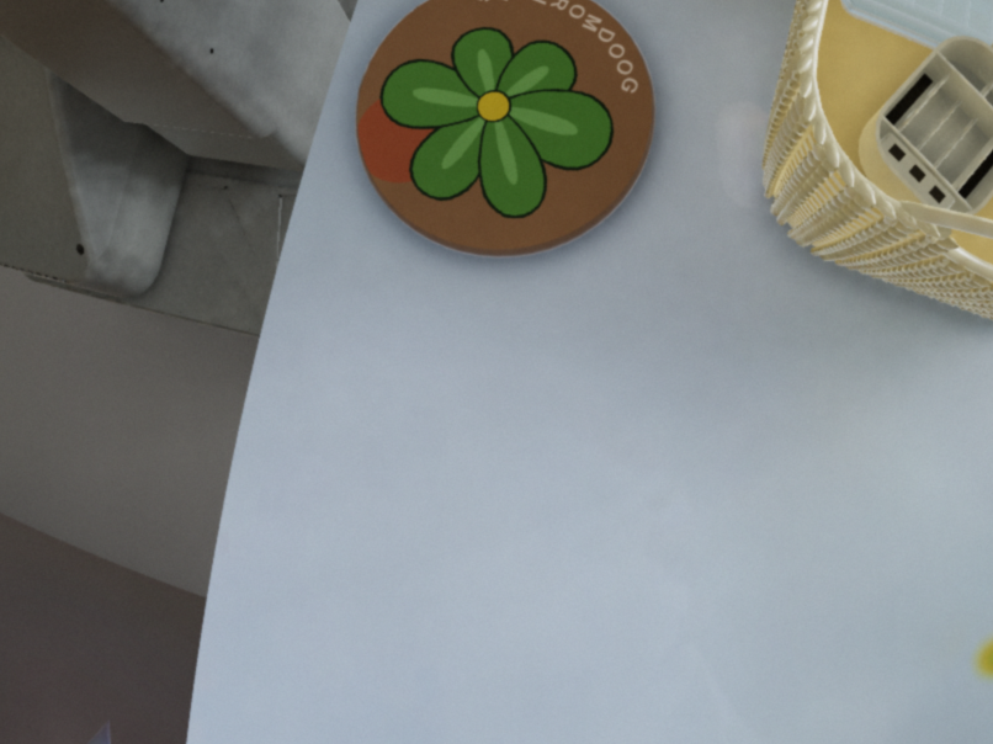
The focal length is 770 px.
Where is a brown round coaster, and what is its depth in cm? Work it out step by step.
Position in the image: (446, 117)
Opposite edges: (355, 117), (655, 117)
Apparent span = 655 − 355 = 300 px
Physical span ≈ 9.7 cm
Distance = focal length × physical span ÷ apparent span = 770 × 9.7 ÷ 300 = 24.9 cm
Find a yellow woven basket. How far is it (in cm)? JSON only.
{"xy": [946, 258], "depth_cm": 15.6}
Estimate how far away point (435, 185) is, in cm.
23.6
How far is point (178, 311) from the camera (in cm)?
74.7
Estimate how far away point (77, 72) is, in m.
0.50
